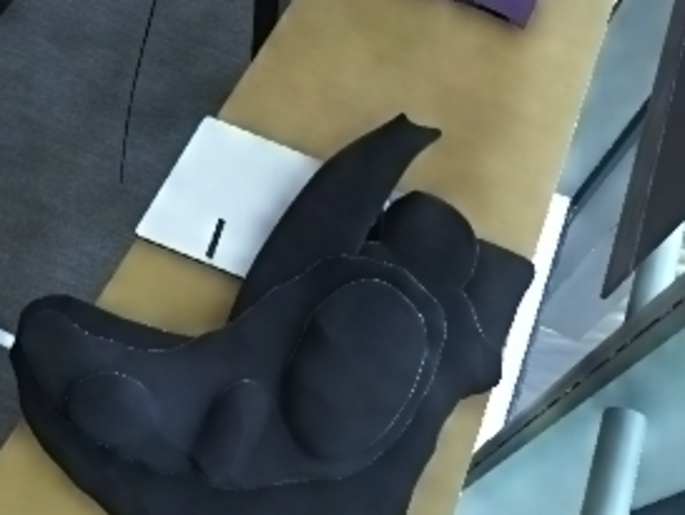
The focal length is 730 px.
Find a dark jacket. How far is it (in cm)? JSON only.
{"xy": [274, 460], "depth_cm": 67.8}
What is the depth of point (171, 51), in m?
1.98
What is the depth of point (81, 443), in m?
0.73
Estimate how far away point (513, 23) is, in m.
1.14
